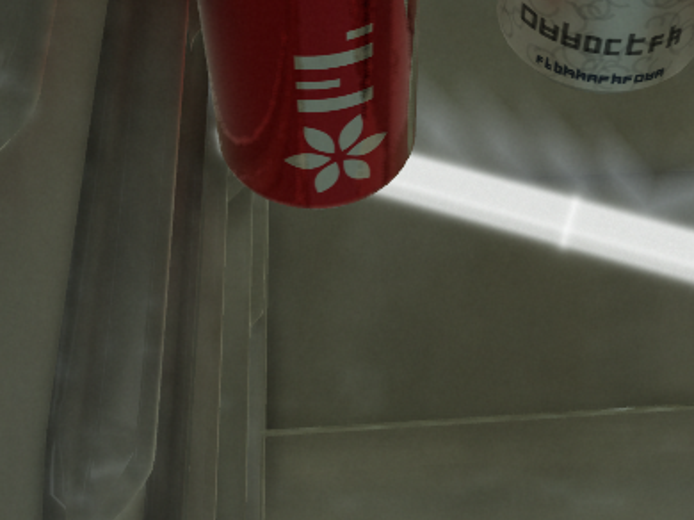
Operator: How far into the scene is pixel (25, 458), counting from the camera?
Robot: 182 millimeters or so.
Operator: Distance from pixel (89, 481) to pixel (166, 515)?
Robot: ~89 millimeters
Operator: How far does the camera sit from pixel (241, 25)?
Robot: I'd estimate 277 millimeters.
